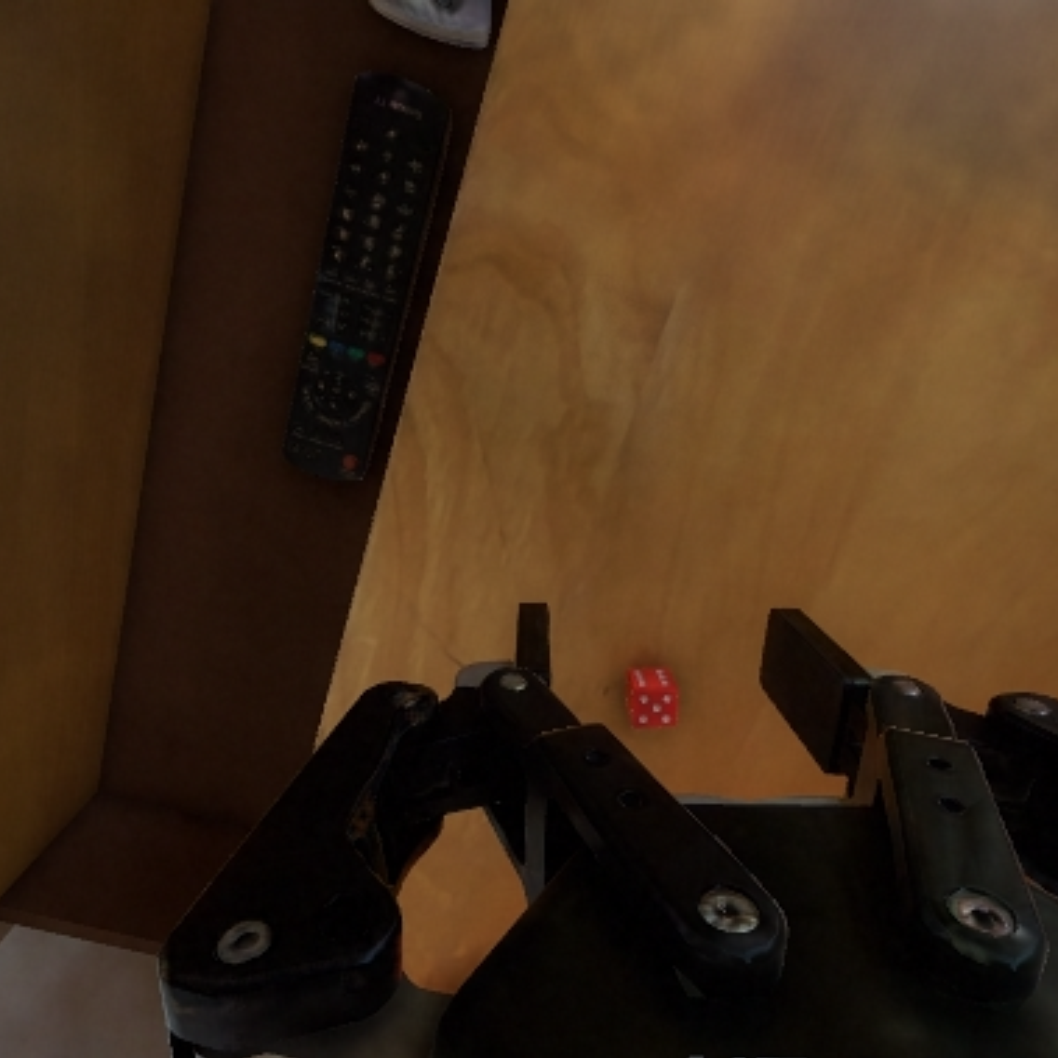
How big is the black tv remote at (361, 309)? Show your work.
Actual size ≈ 21.3 cm
Edge pixels: (328, 479), (407, 81)
Size in pixels = sqrt((407 - 328)^2 + (479 - 81)^2) = 406 px
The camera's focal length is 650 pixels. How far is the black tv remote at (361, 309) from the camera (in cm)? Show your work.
Distance from the camera = focal length * actual size / size in pixels = 650 * 21.3 / 406 = 34.1 cm
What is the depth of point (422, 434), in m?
0.20
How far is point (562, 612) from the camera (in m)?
0.21
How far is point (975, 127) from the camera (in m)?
0.17
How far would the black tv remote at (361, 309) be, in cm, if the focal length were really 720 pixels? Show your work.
Distance from the camera = focal length * actual size / size in pixels = 720 * 21.3 / 406 = 37.8 cm
